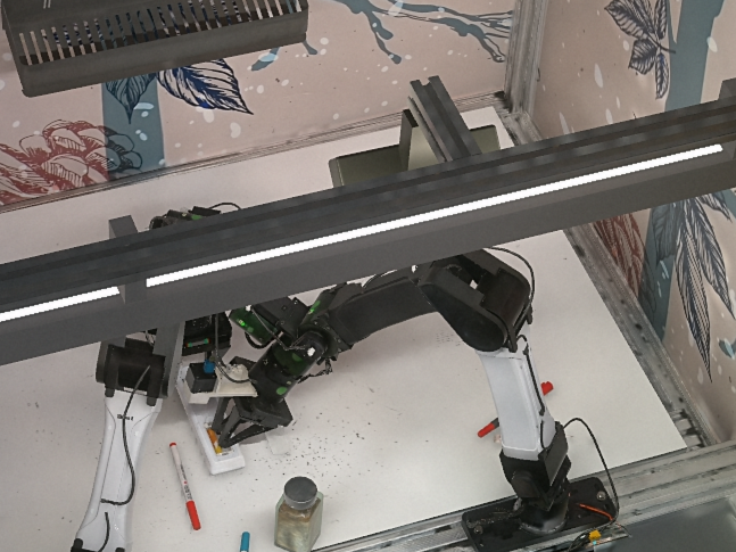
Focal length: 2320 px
the glass jar at (x=300, y=530) distance to camera (meters) = 2.95
measured depth of the spot at pixel (x=681, y=63) (meters) = 3.01
distance camera to the spot at pixel (x=422, y=394) (meters) = 3.19
camera range to the spot at pixel (x=196, y=229) (meters) = 2.00
range to the spot at pixel (x=264, y=319) (meters) = 2.98
the spot at pixel (x=499, y=136) distance from lens (meters) = 3.54
camera range to the spot at pixel (x=708, y=353) (meters) = 3.17
